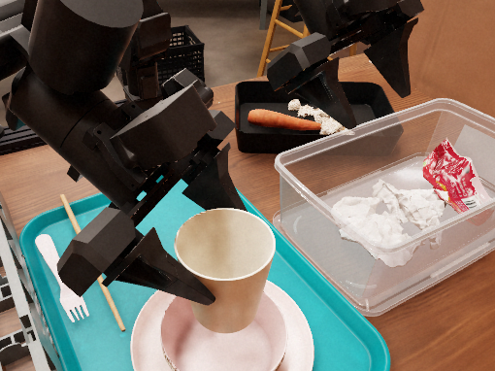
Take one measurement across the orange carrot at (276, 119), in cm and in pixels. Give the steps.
Real size ≈ 12.8 cm
Opposite edges: (247, 116), (321, 125)
Apparent size = √((321 − 247)² + (125 − 116)²) = 75 px
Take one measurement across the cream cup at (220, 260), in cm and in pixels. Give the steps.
Real size ≈ 10.0 cm
Opposite edges: (202, 325), (235, 208)
Apparent size = √((235 − 202)² + (325 − 208)²) = 122 px
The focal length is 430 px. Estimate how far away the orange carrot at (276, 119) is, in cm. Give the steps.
Distance = focal length × real size ÷ apparent size = 430 × 12.8 ÷ 75 = 73.4 cm
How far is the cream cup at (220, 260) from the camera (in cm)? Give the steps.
Distance = focal length × real size ÷ apparent size = 430 × 10.0 ÷ 122 = 35.2 cm
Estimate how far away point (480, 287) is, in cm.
51.1
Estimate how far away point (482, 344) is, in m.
0.457
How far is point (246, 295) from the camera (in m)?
0.319
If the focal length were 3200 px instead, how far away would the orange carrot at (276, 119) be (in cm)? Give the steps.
Distance = focal length × real size ÷ apparent size = 3200 × 12.8 ÷ 75 = 546.1 cm
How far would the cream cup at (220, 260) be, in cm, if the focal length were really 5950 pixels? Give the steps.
Distance = focal length × real size ÷ apparent size = 5950 × 10.0 ÷ 122 = 487.7 cm
